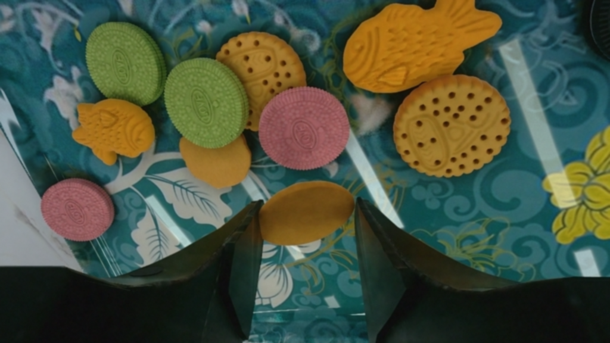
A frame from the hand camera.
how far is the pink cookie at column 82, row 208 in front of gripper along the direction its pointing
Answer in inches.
Looks like 1.6 inches.
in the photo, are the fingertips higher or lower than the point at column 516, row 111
The fingertips are lower in the photo.
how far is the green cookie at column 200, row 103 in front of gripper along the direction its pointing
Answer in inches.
Looks like 1.9 inches.
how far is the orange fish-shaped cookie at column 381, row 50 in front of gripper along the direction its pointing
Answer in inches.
Looks like 1.8 inches.
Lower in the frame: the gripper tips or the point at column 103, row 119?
The gripper tips are lower in the frame.
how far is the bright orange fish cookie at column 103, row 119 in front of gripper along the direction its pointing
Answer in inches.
Looks like 2.2 inches.
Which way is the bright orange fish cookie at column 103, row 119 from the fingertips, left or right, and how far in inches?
Roughly 4.4 inches left for the bright orange fish cookie at column 103, row 119.
